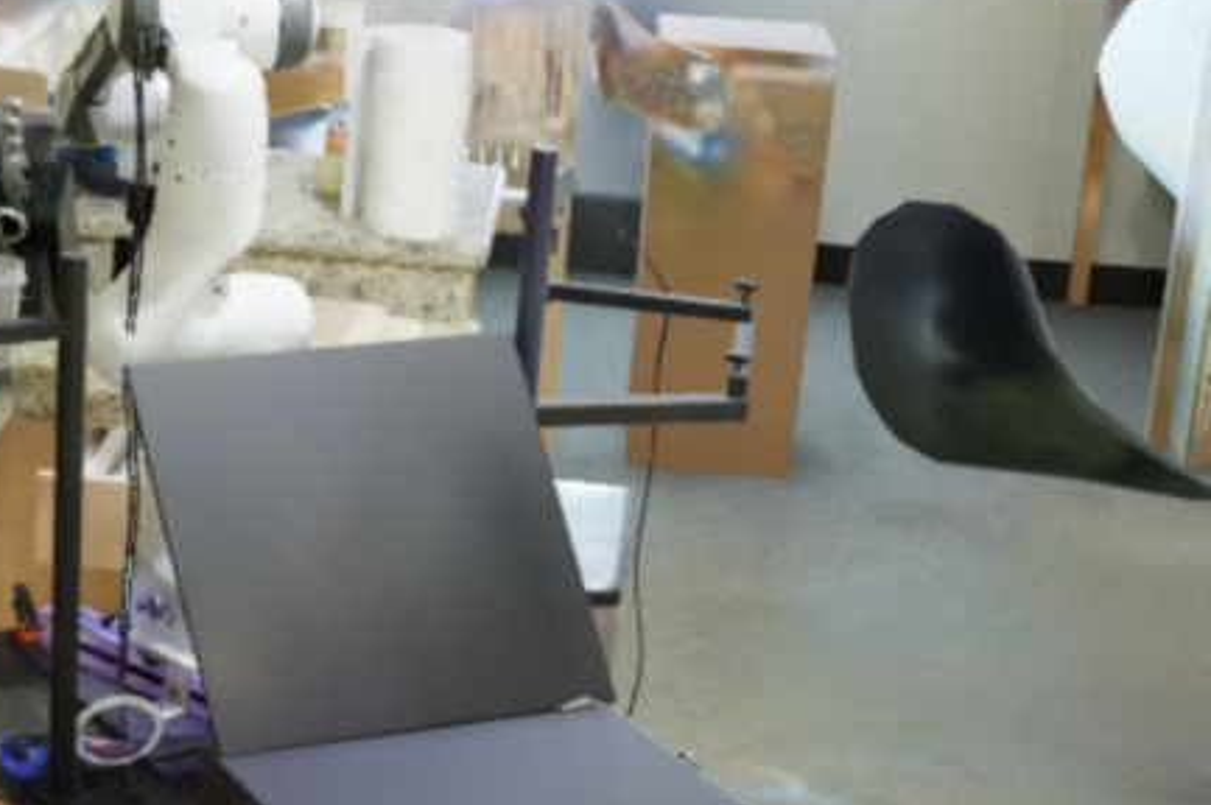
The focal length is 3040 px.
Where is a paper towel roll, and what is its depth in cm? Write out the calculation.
Location: (398, 146)
Edge pixels: (397, 240), (413, 25)
Span in the image = sqrt((413 - 397)^2 + (240 - 25)^2) = 216 px
Real span: about 29.8 cm
Distance = focal length * real span / span in the image = 3040 * 29.8 / 216 = 419.4 cm
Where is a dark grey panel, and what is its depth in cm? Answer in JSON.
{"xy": [342, 515], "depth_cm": 295.8}
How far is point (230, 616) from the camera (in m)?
2.873
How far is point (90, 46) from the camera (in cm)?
339.0
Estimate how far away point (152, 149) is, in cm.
359.0
